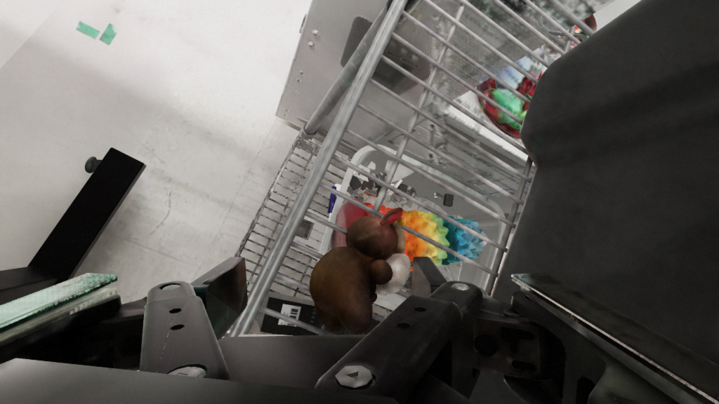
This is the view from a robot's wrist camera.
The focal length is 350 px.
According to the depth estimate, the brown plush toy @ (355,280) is 16.8 cm from the camera.
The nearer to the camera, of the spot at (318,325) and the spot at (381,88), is the spot at (381,88).
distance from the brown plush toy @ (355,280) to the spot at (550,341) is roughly 9.3 cm
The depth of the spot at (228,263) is 13.4 cm.
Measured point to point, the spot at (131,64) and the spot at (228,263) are 93.1 cm apart.
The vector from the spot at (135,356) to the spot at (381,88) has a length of 19.9 cm.
